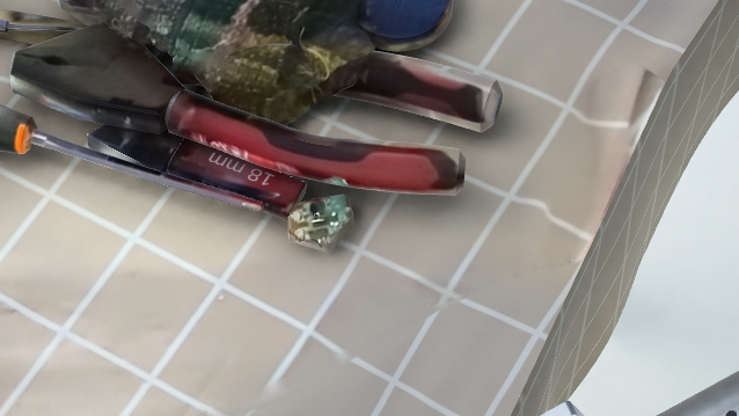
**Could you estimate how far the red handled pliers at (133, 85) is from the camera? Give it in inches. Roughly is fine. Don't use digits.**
Thirty-eight inches

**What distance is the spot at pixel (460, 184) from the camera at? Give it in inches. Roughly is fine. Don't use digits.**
Thirty-seven inches

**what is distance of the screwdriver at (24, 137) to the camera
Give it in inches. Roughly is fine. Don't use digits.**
Thirty-seven inches

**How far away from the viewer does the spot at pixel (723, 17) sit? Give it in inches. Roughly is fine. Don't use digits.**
Forty-one inches

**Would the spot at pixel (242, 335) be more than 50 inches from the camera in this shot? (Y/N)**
N

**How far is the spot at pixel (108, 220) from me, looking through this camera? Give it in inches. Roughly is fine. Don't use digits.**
Thirty-seven inches

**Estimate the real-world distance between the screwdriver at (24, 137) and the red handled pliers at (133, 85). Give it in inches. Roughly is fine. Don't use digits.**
Two inches

